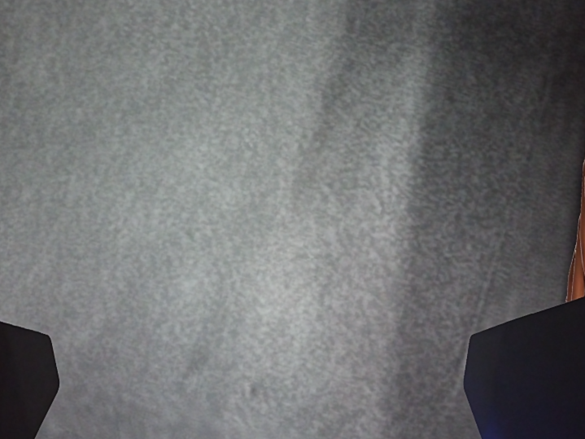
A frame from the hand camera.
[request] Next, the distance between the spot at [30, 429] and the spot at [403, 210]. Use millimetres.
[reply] Roughly 154 millimetres.
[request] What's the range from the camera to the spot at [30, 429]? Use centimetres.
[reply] Looks like 10.2 centimetres.
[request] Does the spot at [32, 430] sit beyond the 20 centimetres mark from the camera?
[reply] no
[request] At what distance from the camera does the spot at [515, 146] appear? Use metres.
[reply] Roughly 0.228 metres from the viewpoint.
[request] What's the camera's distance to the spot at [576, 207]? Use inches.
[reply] 8.9 inches.
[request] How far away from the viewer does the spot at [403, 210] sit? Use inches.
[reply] Estimated at 8.9 inches.
